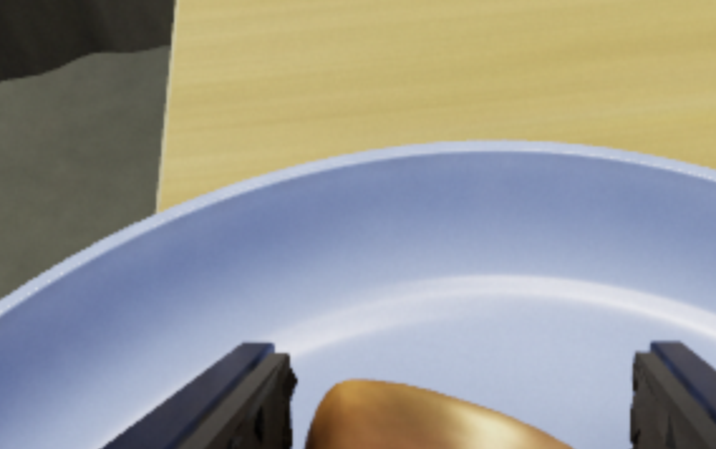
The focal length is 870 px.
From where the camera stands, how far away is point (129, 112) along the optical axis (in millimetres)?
1292

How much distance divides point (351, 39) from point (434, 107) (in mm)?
33

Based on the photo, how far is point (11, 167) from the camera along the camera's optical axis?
124.7cm

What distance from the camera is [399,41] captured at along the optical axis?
221 millimetres

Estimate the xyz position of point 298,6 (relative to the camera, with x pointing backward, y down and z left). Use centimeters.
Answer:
(-23.4, -5.8, 1.5)

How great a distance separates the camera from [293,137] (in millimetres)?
204

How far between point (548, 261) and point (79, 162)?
1.154m

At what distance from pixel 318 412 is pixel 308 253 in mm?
65

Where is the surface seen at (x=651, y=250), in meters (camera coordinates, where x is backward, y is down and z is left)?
(-0.159, 0.005, -0.055)

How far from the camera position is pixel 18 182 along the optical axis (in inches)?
48.36

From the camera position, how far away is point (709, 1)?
22.0cm

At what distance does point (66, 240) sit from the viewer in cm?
115.9

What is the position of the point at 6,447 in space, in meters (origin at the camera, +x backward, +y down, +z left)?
(-0.152, 0.036, 0.057)

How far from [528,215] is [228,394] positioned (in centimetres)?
9.2

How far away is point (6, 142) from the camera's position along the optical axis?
4.192 ft

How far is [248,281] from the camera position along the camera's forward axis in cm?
16.5
